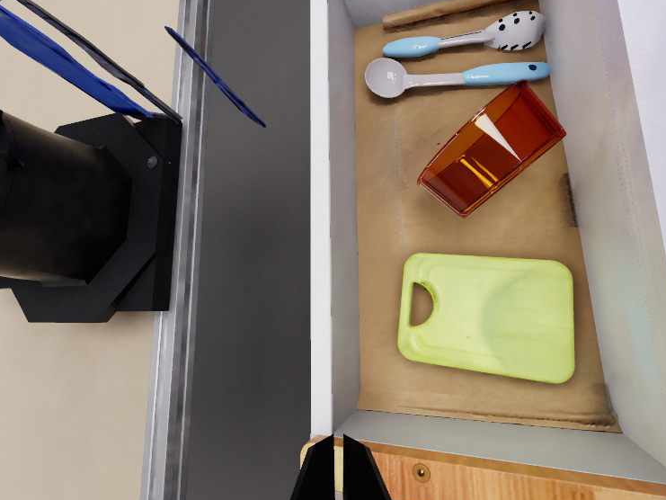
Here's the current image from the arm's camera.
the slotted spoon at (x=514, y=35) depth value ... 260 mm
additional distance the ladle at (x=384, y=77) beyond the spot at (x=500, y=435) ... 101 mm
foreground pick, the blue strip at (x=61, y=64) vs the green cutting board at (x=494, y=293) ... the blue strip
